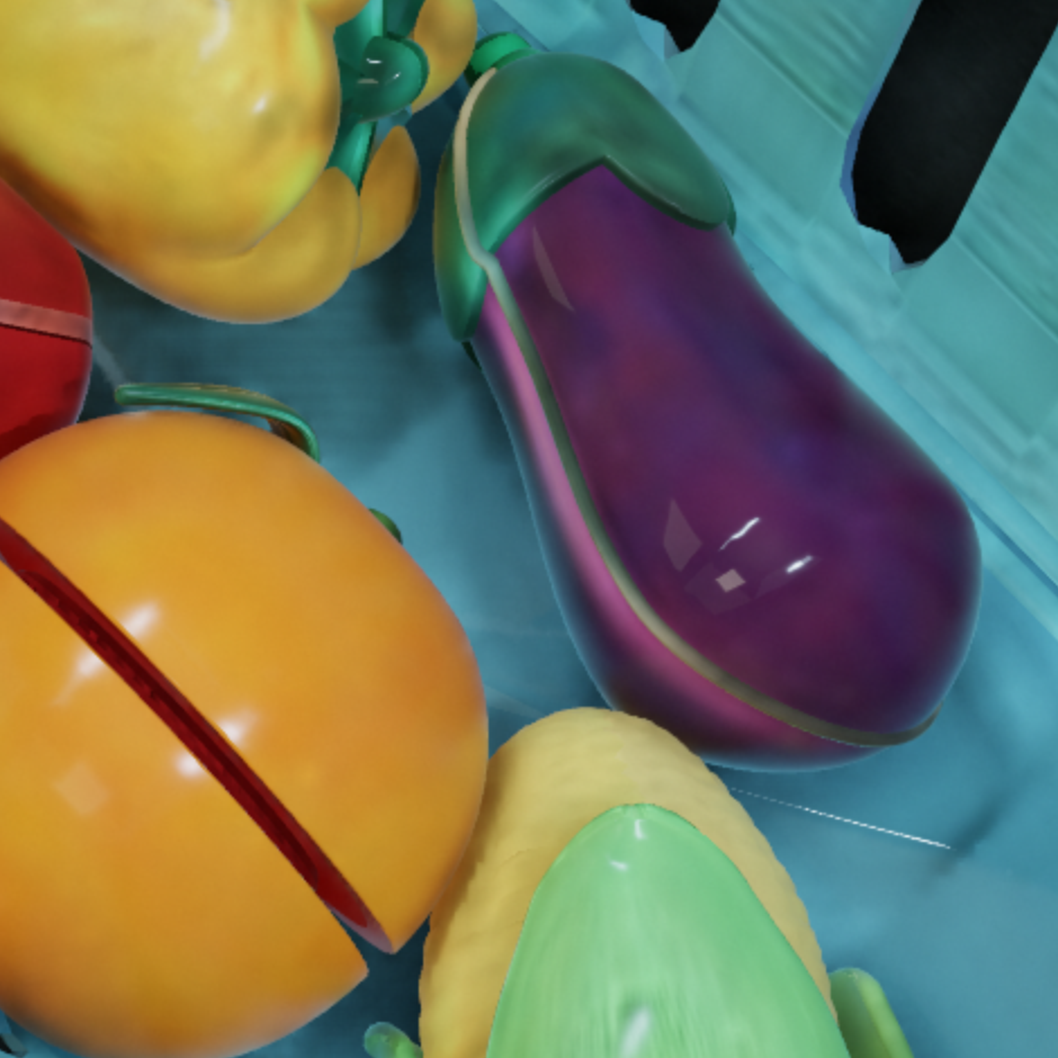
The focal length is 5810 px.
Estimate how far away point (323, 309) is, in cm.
57.4
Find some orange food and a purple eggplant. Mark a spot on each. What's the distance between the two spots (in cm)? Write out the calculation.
Orange food: at (183, 942), depth ≈ 50.5 cm
Purple eggplant: at (786, 631), depth ≈ 52.6 cm
Gap across the image ≈ 6.1 cm
Depth gap = 52.6 - 50.5 = 2.1 cm
Straight-line distance = sqrt(gap across the image^2 + depth gap^2) = sqrt(6.1^2 + 2.1^2) = 6.5 cm
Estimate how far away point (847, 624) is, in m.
0.527
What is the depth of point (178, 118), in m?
0.531
